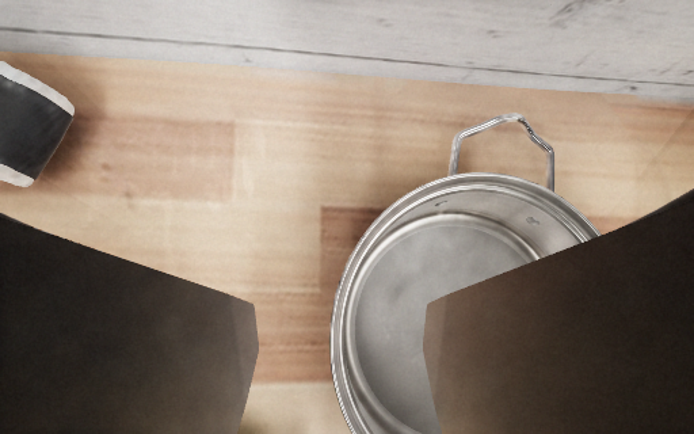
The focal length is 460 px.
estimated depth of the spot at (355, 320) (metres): 0.15
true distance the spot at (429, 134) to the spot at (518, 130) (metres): 0.04
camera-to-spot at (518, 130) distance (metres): 0.18
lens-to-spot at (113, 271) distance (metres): 0.04
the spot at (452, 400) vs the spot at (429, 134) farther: spot at (429, 134)
